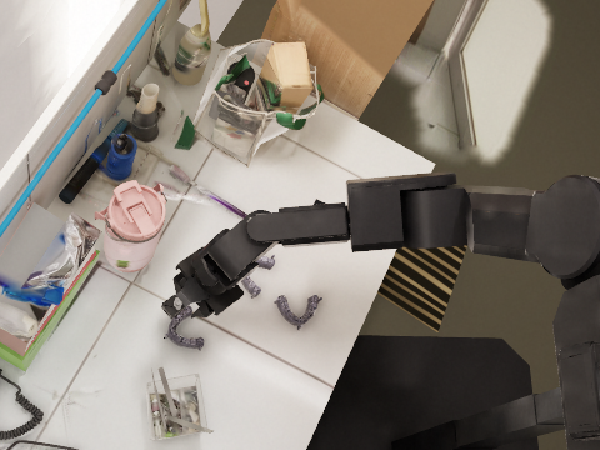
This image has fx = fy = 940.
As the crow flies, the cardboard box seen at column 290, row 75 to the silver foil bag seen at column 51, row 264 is 0.50 m.
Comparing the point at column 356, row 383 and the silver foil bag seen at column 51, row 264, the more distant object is the point at column 356, row 383.
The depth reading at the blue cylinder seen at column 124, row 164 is 1.65 m.
